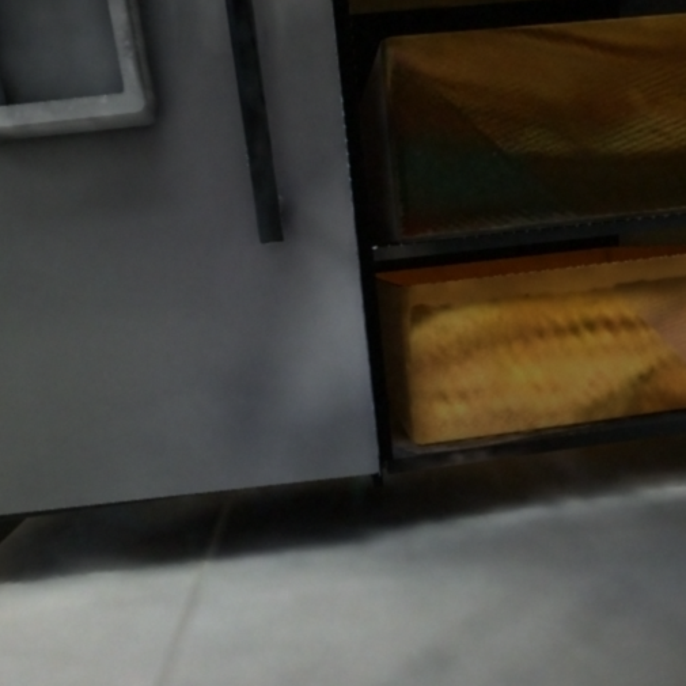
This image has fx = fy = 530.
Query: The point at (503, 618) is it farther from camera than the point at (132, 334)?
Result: No.
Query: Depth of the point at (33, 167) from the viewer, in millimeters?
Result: 338
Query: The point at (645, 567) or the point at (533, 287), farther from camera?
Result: point at (533, 287)
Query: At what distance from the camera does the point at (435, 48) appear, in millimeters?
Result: 345
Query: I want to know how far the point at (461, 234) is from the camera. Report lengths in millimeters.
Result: 368
